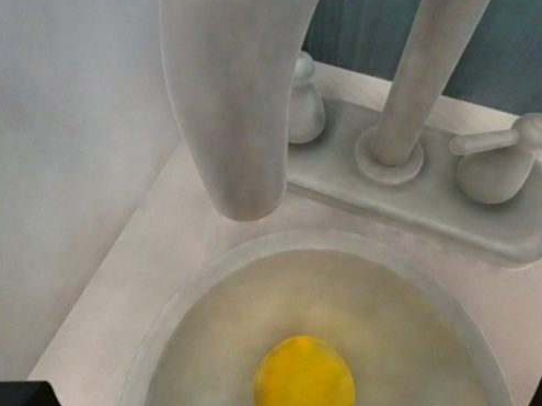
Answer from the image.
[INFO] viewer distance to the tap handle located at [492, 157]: 5 inches
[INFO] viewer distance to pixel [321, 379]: 6 inches
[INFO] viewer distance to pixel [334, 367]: 6 inches
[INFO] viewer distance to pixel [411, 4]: 6 inches
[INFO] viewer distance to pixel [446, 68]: 4 inches
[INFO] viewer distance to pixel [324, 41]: 8 inches
